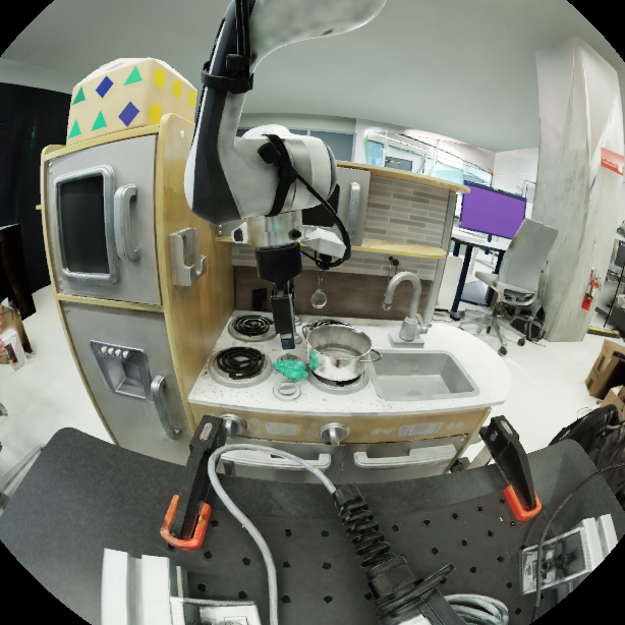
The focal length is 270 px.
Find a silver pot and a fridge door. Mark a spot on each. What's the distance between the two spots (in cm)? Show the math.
Silver pot: pixel (334, 346), depth ≈ 59.6 cm
Fridge door: pixel (136, 406), depth ≈ 45.5 cm
Difference in the image plane ≈ 43.3 cm
Depth difference = 59.6 − 45.5 = 14.1 cm
Total distance = √(difference in the image plane² + depth difference²) = √(43.3² + 14.1²) = 45.5 cm
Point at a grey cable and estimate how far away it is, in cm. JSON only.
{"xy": [232, 447], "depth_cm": 17.4}
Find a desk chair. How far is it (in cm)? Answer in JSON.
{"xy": [508, 291], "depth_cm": 162.7}
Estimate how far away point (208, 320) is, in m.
0.546
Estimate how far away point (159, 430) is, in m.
0.482
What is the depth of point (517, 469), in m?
0.150
